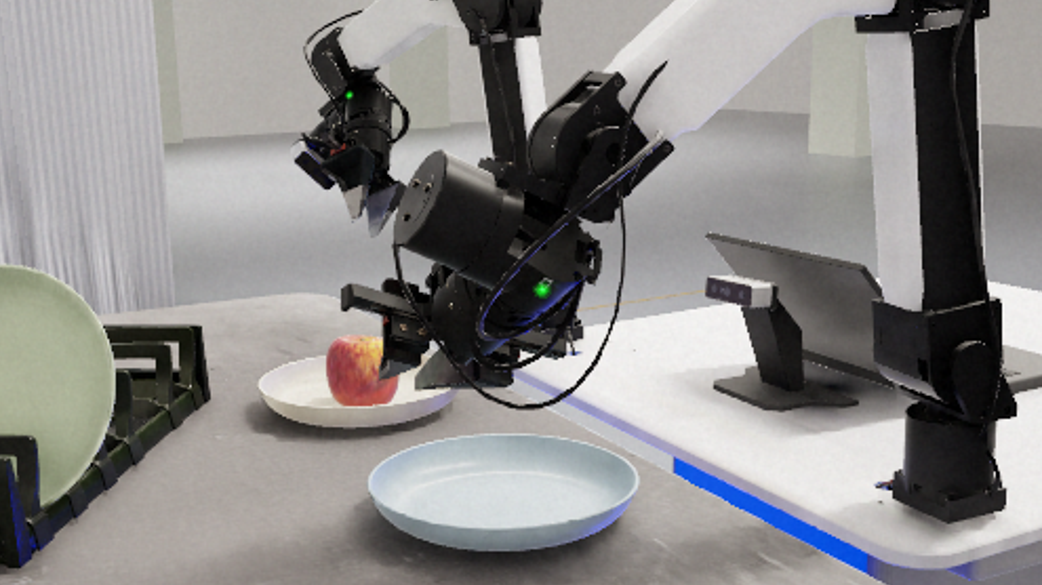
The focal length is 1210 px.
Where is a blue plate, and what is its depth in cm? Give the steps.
Pixel: (455, 497)
Opposite edges: (368, 492), (635, 492)
Span in pixels = 635 - 368 = 267 px
True span ~ 19.5 cm
Distance = focal length * true span / span in pixels = 1210 * 19.5 / 267 = 88.4 cm
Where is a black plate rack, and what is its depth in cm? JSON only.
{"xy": [5, 525], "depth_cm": 80.4}
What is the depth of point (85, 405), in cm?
89.6
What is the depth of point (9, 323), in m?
0.917
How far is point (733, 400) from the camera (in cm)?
115.1
